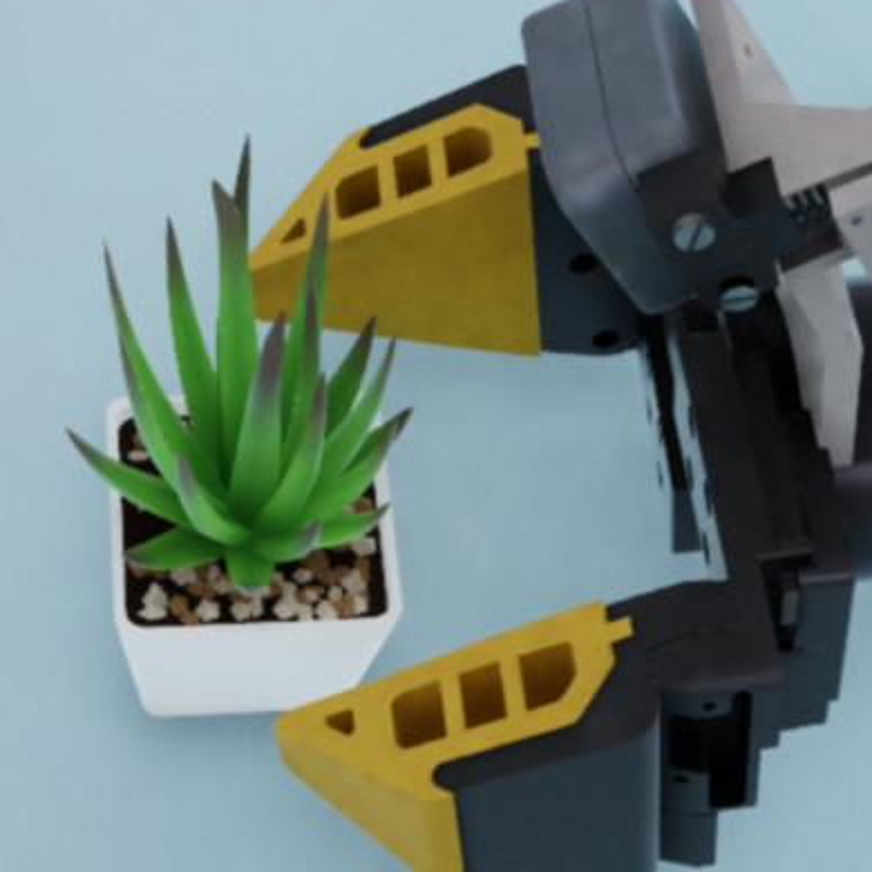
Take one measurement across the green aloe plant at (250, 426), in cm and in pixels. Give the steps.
True span: about 5.1 cm
Opposite edges: (92, 467), (384, 392)
Span in the image = sqrt((384 - 92)^2 + (467 - 392)^2) = 301 px
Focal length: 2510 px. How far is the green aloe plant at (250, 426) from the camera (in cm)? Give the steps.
Depth = focal length * true span / span in the image = 2510 * 5.1 / 301 = 42.5 cm
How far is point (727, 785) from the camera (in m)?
0.430
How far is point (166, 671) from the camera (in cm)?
45.7
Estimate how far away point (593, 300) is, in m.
0.504
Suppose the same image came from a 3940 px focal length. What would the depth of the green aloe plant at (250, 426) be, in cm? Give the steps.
Depth = focal length * true span / span in the image = 3940 * 5.1 / 301 = 66.8 cm
